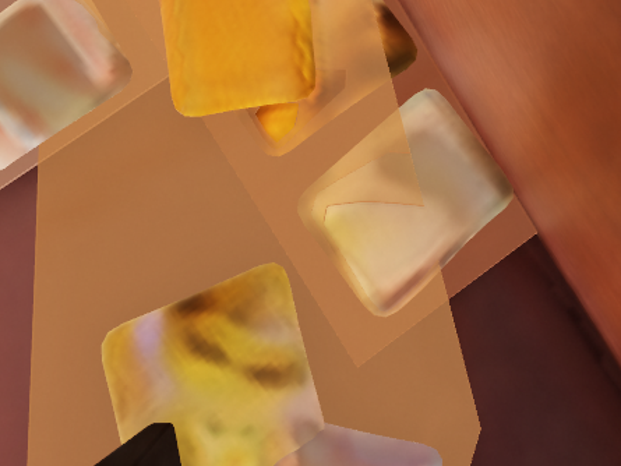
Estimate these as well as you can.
I need the distance from the fingertips to the flat tan packaging near (457, 173). In millimeters, please. Approx. 63 millimeters
How far is the point at (258, 389) laterally from where the fingertips are? In millimeters, please. Left: 26 millimeters
